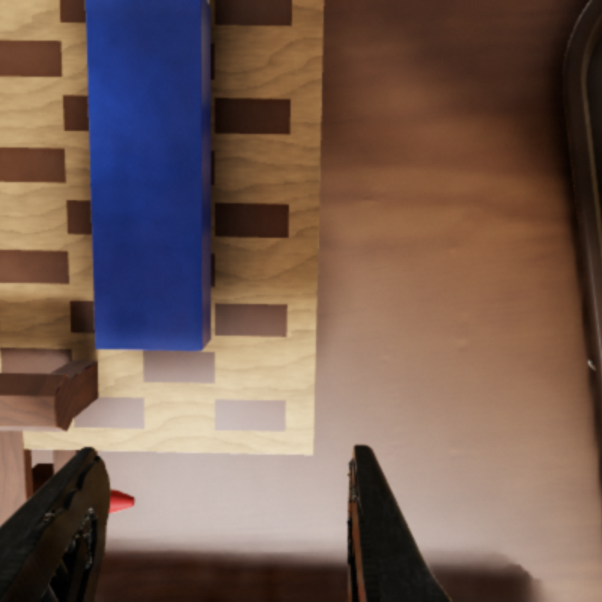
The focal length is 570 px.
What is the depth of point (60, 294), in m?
0.174
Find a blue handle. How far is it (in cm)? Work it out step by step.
Location: (173, 51)
Endpoints: (90, 176), (210, 176)
Apparent span = 210 − 90 = 120 px
Actual span ≈ 3.2 cm
Depth = focal length × actual span ÷ apparent span = 570 × 3.2 ÷ 120 = 15.2 cm
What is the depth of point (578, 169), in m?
0.223
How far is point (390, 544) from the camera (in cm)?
8.2
